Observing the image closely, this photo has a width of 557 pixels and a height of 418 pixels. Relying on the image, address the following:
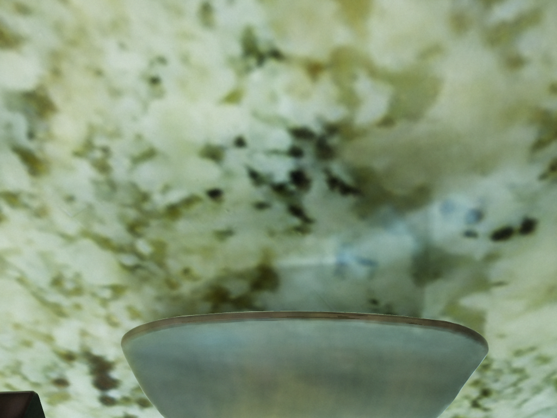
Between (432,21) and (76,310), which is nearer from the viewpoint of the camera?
(432,21)

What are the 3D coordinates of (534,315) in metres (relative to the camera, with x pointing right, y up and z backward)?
(0.063, -0.026, -0.138)

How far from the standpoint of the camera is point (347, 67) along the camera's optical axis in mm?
102

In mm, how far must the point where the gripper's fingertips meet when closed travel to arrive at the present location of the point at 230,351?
17

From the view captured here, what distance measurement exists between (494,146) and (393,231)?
0.090 ft

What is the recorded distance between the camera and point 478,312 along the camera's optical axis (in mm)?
138

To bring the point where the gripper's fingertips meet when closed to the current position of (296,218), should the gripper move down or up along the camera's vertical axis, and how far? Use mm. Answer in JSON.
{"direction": "up", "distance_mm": 29}

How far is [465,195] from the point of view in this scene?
11.8 cm

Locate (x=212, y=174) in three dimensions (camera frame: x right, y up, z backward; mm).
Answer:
(-13, 7, -115)

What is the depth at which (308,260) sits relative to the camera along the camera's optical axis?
12.9 centimetres

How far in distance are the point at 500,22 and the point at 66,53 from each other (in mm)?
76

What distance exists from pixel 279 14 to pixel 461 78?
35 millimetres

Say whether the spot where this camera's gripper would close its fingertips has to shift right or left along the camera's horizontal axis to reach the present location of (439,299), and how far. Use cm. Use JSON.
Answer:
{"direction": "right", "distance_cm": 3.5}

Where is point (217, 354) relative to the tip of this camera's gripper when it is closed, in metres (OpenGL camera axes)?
(-0.017, 0.001, -0.010)

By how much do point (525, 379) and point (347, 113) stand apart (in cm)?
9.5

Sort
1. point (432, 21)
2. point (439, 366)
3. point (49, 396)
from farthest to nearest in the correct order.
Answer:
point (49, 396) > point (439, 366) > point (432, 21)

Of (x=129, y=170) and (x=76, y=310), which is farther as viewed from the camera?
(x=76, y=310)

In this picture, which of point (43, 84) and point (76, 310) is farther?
point (76, 310)

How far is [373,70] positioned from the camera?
0.102m

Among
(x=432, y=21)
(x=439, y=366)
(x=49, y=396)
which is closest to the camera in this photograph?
(x=432, y=21)

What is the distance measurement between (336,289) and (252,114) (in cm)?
4.9

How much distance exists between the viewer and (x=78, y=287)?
0.438 feet

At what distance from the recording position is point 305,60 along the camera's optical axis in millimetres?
101

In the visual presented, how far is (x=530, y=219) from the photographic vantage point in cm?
12.2

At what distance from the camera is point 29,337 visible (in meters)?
0.143

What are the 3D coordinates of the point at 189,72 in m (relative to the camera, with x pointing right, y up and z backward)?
(-0.016, 0.025, -0.103)

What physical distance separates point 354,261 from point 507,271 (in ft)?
0.117
